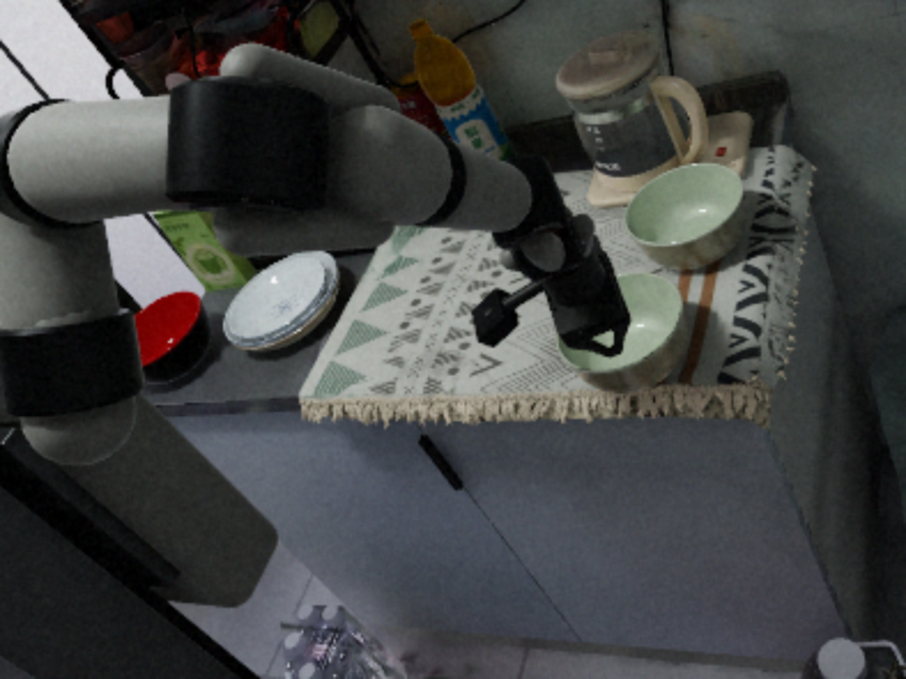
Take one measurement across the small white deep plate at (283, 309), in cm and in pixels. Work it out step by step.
Actual size ≈ 16.8 cm
Edges: (233, 333), (324, 265)
Apparent size = √((324 - 233)² + (333 - 265)²) = 114 px
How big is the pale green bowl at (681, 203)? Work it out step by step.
Actual size ≈ 14.8 cm
Edges: (630, 236), (744, 198)
Apparent size = √((744 - 630)² + (236 - 198)²) = 120 px
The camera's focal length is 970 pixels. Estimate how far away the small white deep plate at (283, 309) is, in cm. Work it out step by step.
Depth = focal length × actual size / apparent size = 970 × 16.8 / 114 = 142.9 cm
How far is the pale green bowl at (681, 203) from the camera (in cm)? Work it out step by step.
Depth = focal length × actual size / apparent size = 970 × 14.8 / 120 = 119.6 cm
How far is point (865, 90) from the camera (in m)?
1.331
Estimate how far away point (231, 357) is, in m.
1.482
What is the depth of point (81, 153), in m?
0.572
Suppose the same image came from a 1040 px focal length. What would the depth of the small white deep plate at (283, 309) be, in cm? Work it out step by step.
Depth = focal length × actual size / apparent size = 1040 × 16.8 / 114 = 153.3 cm
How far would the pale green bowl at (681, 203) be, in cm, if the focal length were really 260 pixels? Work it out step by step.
Depth = focal length × actual size / apparent size = 260 × 14.8 / 120 = 32.1 cm
